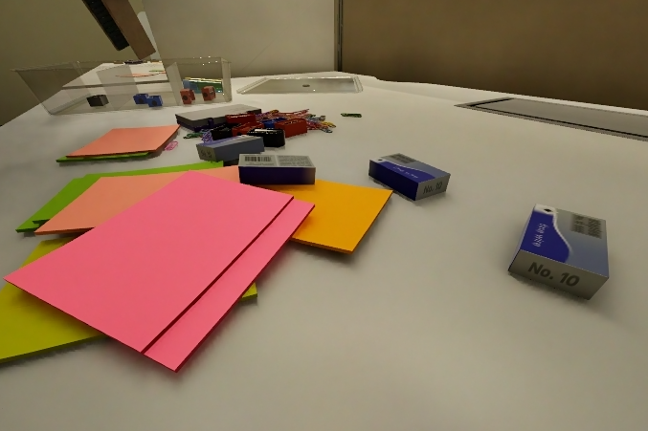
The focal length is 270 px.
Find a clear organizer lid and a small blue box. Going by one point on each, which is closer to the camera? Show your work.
Clear organizer lid: at (341, 81), depth ≈ 68.7 cm
Small blue box: at (547, 257), depth ≈ 10.8 cm
Compare the depths: 10.8 < 68.7
Closer: small blue box
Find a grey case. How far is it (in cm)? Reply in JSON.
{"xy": [189, 122], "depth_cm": 32.2}
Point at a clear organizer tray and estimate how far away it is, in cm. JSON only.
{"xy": [117, 84], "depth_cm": 40.6}
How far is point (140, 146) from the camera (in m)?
0.26
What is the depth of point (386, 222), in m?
0.16
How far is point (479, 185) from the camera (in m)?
0.19
